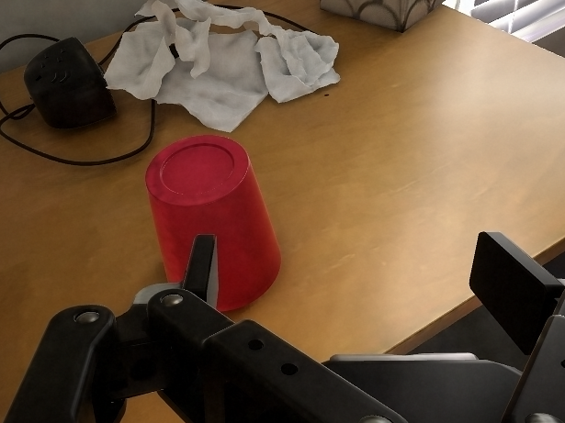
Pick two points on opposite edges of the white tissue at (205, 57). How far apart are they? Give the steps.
Real size ≈ 17.7 cm
Opposite edges: (135, 31), (303, 94)
Apparent size = √((303 − 135)² + (94 − 31)²) = 179 px
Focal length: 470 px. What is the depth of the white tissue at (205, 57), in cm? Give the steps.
Distance from the camera = focal length × real size / apparent size = 470 × 17.7 / 179 = 46.5 cm
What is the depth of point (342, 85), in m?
0.432
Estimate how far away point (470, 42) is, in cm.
45.5
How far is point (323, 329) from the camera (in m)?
0.271
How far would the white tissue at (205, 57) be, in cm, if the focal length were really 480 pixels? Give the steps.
Distance from the camera = focal length × real size / apparent size = 480 × 17.7 / 179 = 47.5 cm
